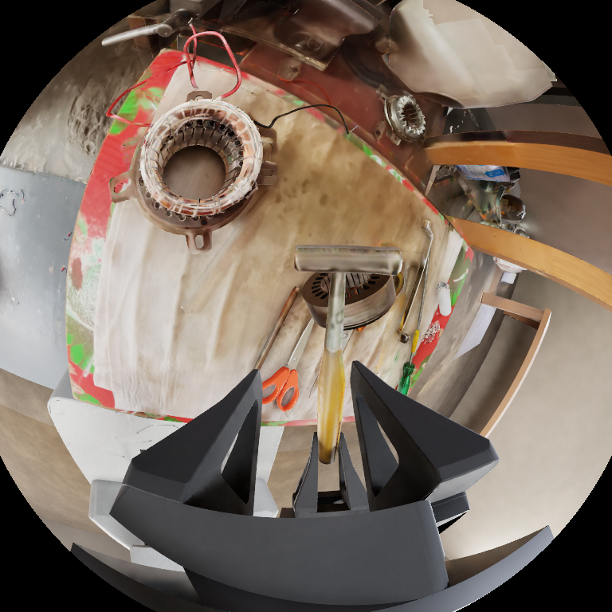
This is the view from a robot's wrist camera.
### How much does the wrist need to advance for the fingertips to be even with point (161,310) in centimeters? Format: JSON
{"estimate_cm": 10.7}

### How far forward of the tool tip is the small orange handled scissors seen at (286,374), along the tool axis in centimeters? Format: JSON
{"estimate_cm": 14.4}

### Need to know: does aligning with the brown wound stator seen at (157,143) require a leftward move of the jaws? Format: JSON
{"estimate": true}

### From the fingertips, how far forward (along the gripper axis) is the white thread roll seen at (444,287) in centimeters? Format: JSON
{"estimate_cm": 27.0}

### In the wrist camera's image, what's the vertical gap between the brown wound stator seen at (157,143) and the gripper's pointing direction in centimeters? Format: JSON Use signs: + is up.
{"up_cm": 12.5}

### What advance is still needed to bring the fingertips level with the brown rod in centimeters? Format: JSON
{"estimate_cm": 14.5}

